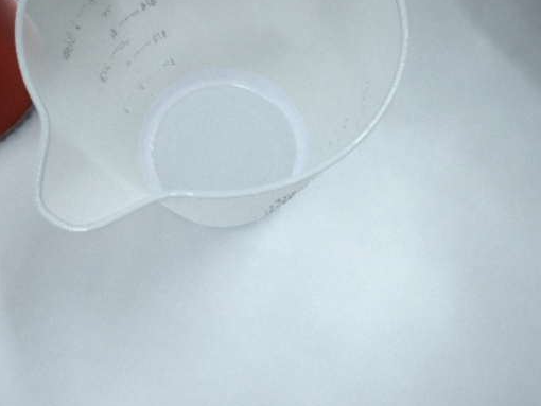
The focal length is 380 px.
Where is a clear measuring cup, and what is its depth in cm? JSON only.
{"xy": [127, 20], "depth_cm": 11.8}
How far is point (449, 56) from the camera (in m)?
0.183
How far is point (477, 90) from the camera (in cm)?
17.9
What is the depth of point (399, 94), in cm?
17.5
